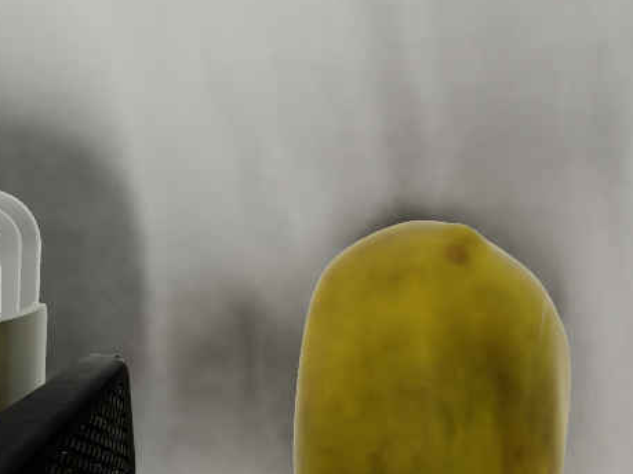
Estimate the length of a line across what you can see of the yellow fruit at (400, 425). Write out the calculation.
Real size: about 4.4 cm
Opposite edges: (295, 416), (565, 441)
Apparent size = sqrt((565 - 295)^2 + (441 - 416)^2) = 271 px
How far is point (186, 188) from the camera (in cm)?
17.3
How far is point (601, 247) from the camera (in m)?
0.17
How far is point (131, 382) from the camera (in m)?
0.17
